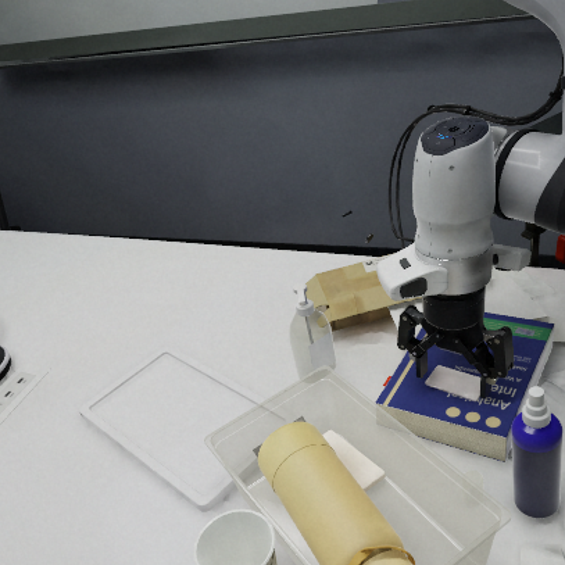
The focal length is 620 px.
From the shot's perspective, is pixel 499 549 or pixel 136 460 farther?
pixel 136 460

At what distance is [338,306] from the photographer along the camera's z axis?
3.348 feet

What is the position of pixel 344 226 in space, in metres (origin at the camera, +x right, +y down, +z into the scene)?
(0.246, -0.209, 2.469)

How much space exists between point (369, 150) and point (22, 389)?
1.52 meters

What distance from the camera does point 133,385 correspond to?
1.03 meters

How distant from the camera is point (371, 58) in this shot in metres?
2.06

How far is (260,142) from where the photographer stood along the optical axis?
239.8 cm

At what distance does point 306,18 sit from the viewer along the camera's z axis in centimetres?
204.5

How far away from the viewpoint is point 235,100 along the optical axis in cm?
233.8

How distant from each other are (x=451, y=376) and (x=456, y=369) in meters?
0.02

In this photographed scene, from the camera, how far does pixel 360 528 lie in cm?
63.2

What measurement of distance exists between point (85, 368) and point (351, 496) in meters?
0.63

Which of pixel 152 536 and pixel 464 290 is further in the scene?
pixel 152 536

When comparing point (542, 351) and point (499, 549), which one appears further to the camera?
point (542, 351)

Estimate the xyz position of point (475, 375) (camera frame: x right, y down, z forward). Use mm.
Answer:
(267, 131, 845)

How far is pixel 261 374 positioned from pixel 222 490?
24.4 cm

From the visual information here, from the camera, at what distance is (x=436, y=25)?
6.092 feet
